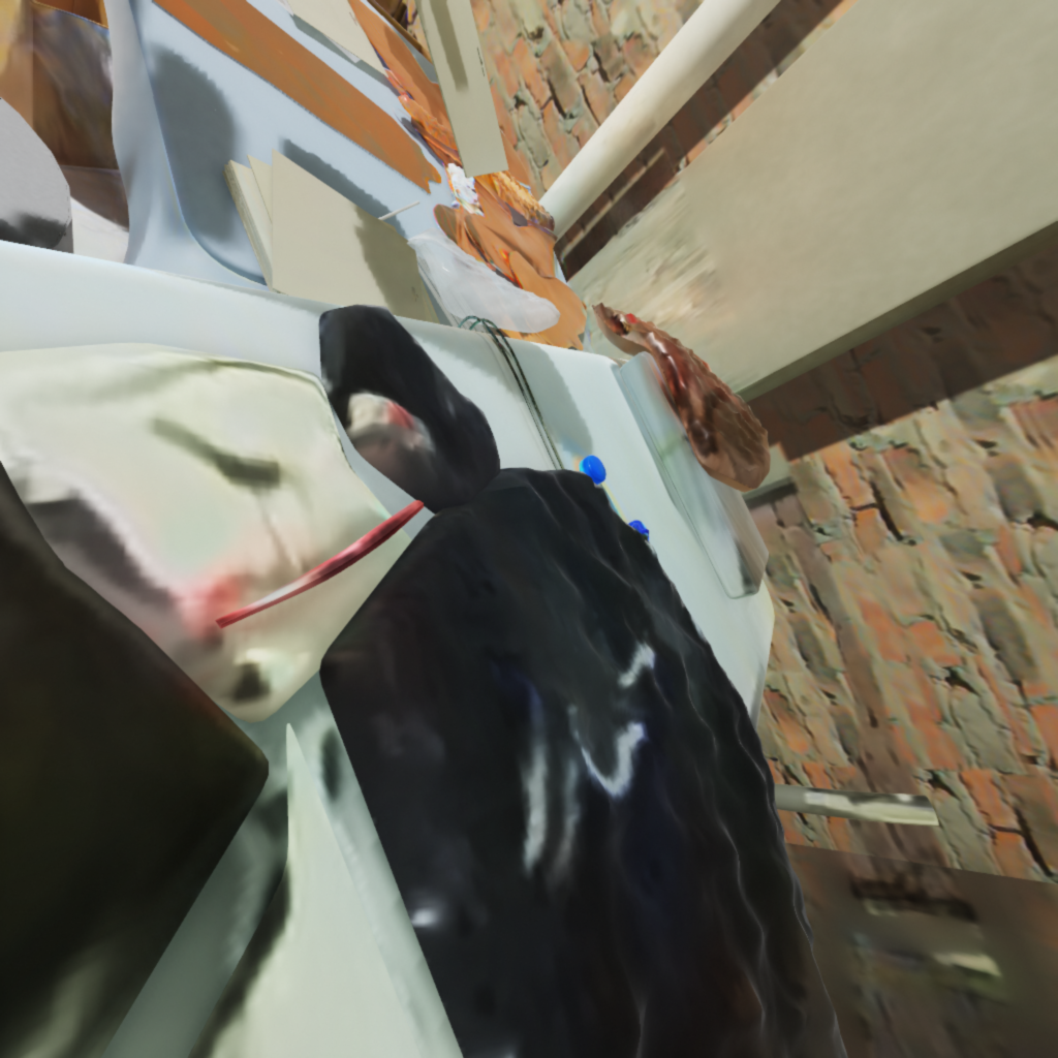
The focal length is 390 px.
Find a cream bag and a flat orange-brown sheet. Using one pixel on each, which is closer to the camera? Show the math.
Cream bag: at (187, 506), depth ≈ 13.9 cm
Flat orange-brown sheet: at (281, 64), depth ≈ 50.5 cm
Compare the depths: 13.9 < 50.5
Answer: cream bag
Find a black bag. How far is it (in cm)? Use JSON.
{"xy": [602, 719], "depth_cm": 22.7}
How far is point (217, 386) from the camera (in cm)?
15.8
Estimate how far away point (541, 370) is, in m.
0.394
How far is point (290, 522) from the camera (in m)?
0.162
